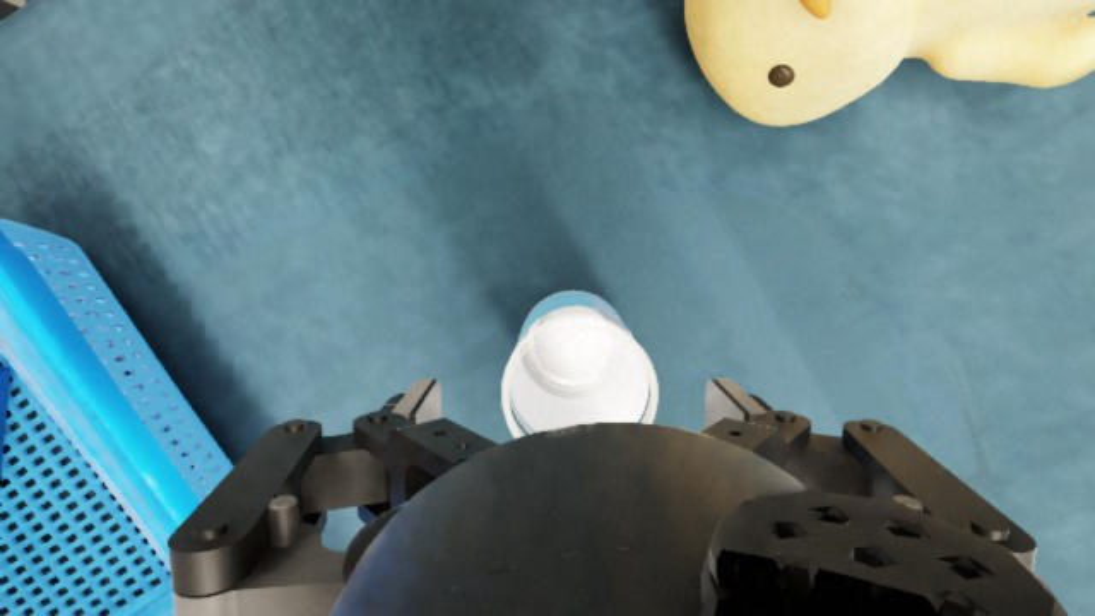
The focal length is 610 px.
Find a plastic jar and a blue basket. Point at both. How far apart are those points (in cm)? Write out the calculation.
Plastic jar: pixel (584, 373), depth ≈ 22.8 cm
Blue basket: pixel (118, 413), depth ≈ 22.7 cm
Difference in the image plane ≈ 17.4 cm
Depth difference = 22.8 - 22.7 = 0.1 cm
Straight-line distance = √(difference in the image plane² + depth difference²) = √(17.4² + 0.1²) = 17.4 cm
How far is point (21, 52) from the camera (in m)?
0.303
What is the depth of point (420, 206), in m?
0.310
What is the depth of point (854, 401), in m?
0.319
